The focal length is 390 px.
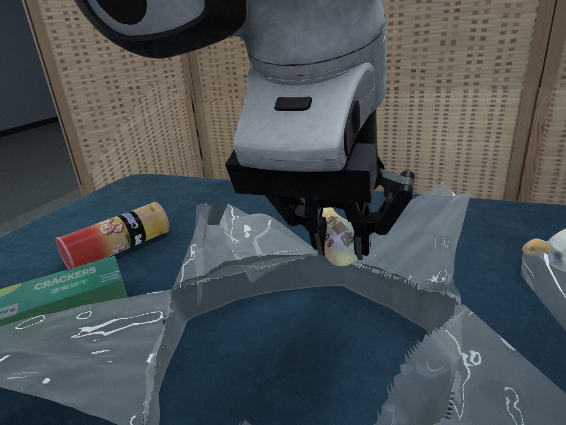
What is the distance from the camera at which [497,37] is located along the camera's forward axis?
2.924 ft

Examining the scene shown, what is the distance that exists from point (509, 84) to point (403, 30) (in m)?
0.280

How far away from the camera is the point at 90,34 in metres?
1.038

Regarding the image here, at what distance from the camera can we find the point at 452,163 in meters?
1.044

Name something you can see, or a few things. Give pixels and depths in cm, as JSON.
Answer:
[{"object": "bag", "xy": [246, 249], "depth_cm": 54.5}]

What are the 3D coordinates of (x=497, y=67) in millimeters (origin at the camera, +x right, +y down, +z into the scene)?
(498, -336, 916)

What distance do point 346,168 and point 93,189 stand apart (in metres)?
1.094

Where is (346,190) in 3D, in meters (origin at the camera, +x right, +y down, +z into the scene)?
(0.038, -0.013, 0.234)

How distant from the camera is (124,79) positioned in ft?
3.702

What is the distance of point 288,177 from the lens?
24.0cm

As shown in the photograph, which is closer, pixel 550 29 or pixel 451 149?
pixel 550 29

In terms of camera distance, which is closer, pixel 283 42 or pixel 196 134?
pixel 283 42

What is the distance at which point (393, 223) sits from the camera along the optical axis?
0.336 meters

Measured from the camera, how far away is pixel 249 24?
217 millimetres

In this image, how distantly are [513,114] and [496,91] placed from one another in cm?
7.2

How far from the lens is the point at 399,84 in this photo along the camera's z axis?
1012mm

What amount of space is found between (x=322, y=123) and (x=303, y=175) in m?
0.035

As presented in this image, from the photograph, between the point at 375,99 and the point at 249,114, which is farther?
the point at 375,99
